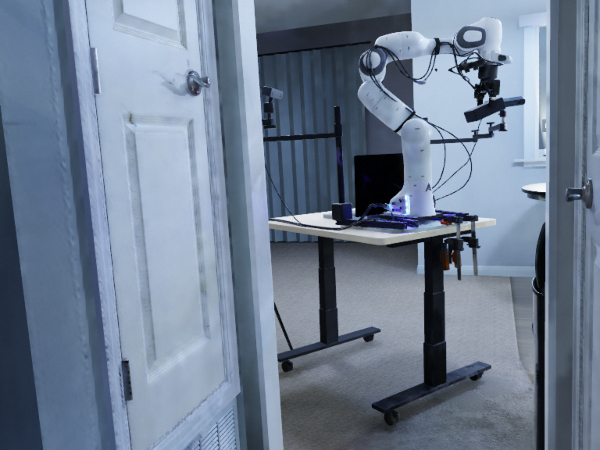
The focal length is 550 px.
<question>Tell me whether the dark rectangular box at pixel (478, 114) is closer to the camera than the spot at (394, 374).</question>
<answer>Yes</answer>
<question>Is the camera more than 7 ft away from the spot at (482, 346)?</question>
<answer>Yes</answer>
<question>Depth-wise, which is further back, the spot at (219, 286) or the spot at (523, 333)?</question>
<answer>The spot at (523, 333)</answer>
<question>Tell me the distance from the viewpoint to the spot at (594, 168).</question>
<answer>Approximately 3.8 ft</answer>
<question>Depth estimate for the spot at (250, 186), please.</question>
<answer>Approximately 5.4 ft</answer>
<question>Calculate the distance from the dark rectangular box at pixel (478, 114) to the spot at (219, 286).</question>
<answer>Approximately 4.2 ft</answer>
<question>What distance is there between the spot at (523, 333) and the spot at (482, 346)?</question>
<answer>Approximately 1.1 ft</answer>
